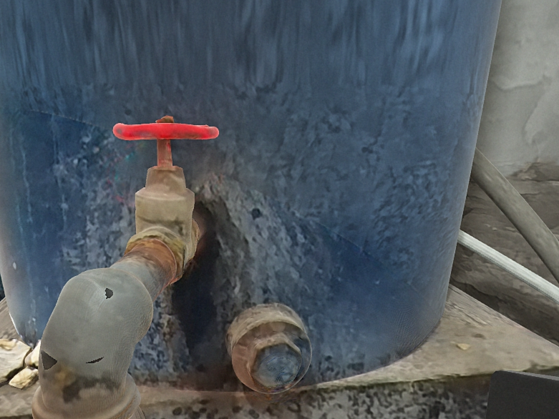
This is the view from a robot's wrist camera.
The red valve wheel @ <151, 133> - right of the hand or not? No
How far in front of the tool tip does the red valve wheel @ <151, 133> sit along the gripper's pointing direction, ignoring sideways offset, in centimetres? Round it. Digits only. 14
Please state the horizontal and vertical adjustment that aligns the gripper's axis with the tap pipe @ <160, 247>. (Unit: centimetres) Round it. 4 left; 0 up
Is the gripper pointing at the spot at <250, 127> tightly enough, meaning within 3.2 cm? No
